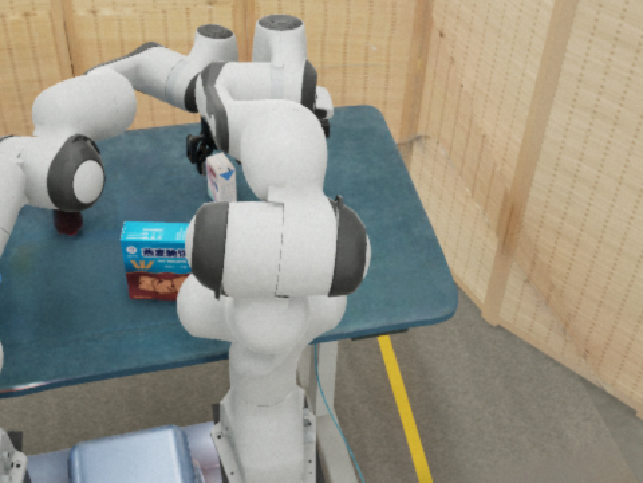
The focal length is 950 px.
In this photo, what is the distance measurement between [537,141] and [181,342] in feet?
3.634

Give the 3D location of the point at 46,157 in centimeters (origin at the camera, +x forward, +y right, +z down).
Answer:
(144.9, -42.1, -12.8)

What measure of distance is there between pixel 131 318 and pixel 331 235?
0.860m

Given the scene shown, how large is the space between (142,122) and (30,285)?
110.2 centimetres

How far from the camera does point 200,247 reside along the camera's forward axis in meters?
1.077

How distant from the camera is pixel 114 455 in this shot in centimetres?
159.3

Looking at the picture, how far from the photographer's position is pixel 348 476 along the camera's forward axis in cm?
247.9

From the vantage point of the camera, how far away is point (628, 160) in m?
2.248

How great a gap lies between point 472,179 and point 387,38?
47.1cm

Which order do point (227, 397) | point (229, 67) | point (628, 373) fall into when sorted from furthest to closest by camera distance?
point (628, 373) → point (227, 397) → point (229, 67)

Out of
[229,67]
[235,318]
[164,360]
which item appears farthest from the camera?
[164,360]

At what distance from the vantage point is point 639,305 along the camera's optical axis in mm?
2463

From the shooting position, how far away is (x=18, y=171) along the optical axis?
1.416 meters

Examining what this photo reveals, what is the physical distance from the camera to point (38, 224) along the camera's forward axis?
2024mm

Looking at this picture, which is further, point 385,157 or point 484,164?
point 484,164

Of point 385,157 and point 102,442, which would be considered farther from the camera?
point 385,157

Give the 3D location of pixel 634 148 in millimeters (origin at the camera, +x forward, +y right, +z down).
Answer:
(2220, 736, -219)

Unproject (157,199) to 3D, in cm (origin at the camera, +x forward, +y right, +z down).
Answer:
(209.5, -36.3, -9.3)

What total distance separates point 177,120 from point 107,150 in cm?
71.7

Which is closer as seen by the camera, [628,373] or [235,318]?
[235,318]

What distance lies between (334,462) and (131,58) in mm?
1250

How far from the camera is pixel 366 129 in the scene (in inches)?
90.54

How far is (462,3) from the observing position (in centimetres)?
248.2
